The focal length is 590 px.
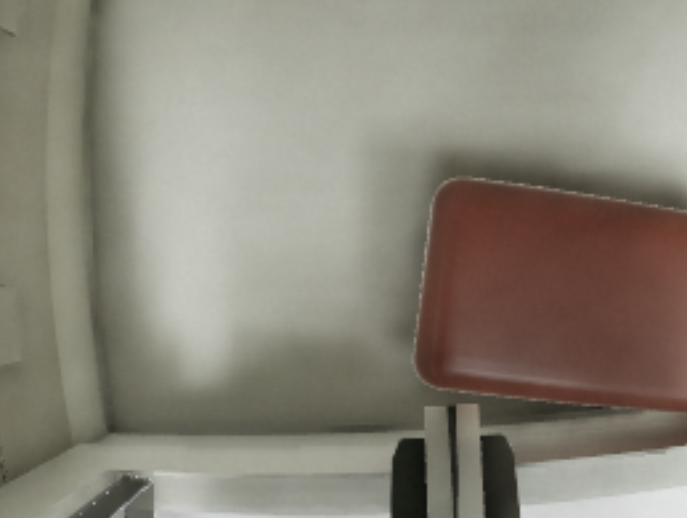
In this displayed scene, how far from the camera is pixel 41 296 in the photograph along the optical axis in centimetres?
16.8

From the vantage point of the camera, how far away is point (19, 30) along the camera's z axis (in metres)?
0.156

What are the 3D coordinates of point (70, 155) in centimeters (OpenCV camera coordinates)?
(-9.5, -3.6, 18.7)

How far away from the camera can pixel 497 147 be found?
6.75 inches

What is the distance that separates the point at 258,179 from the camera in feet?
0.605

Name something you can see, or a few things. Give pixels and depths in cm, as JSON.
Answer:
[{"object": "reddish-brown block", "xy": [537, 282], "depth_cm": 13.5}]

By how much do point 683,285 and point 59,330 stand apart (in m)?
0.185

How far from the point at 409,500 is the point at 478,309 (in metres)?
0.052

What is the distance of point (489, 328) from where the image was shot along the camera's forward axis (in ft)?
0.450

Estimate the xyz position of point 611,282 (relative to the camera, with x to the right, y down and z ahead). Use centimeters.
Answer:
(6.5, 0.5, 13.2)

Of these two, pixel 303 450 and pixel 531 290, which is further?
pixel 303 450

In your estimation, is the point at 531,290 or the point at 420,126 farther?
the point at 420,126

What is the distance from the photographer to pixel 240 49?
185mm

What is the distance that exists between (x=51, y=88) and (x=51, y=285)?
0.064 meters

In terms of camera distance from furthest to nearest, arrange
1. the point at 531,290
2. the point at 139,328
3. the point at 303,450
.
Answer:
the point at 139,328 → the point at 303,450 → the point at 531,290

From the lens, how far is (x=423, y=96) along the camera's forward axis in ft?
0.574

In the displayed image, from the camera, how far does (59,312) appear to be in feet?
0.583

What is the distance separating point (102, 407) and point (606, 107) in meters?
0.197
